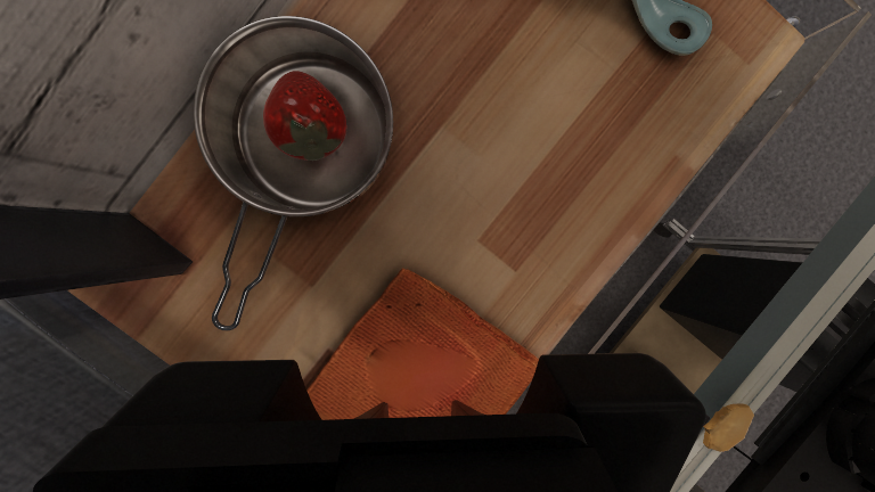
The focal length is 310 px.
What's the horizontal offset of the red strawberry located at 303,124 from the tool tip in this view? Roughly is fine.
Left: 5 cm.
Is the surface at 377,295 rightward of where the gripper currently is? Reply YES or NO.
NO.
How far forward of the tool tip is the silver metal pan located at 319,190, along the tool axis? Roughly is fine.
About 8 cm.
Is the gap between the fingertips and the light blue brush located at 654,17 smaller than 20 cm? Reply YES or NO.
NO.
does the gripper's pointing line pass within 5 cm of the surface at 353,174
Reply YES or NO.
NO.
